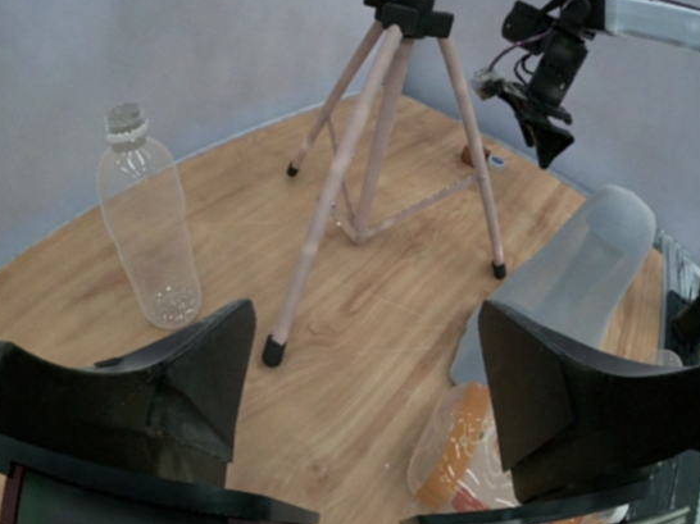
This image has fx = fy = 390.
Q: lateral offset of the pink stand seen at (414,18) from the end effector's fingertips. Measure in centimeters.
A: 3.6 cm to the right
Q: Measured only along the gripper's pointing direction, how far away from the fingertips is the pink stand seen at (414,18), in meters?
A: About 0.225 m
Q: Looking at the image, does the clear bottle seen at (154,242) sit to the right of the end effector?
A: No
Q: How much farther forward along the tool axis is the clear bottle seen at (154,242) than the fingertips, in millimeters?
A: About 87 mm
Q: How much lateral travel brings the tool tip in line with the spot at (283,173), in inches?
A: 4.5 in to the left
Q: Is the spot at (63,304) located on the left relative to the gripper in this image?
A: Yes
